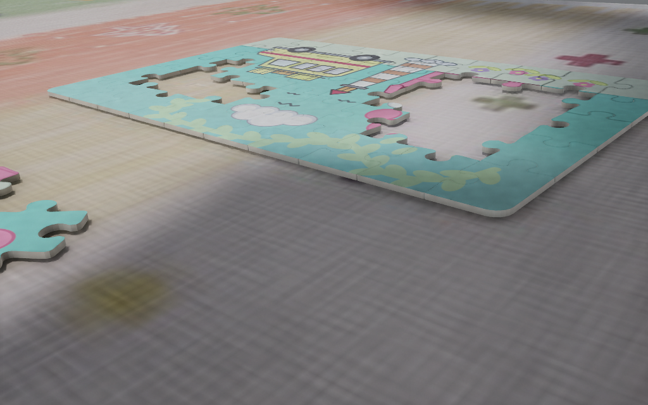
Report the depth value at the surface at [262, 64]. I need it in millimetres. 221 millimeters
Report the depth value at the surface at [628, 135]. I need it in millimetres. 145 millimeters
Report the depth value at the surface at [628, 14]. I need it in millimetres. 293 millimeters
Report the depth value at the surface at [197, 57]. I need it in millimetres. 237 millimeters
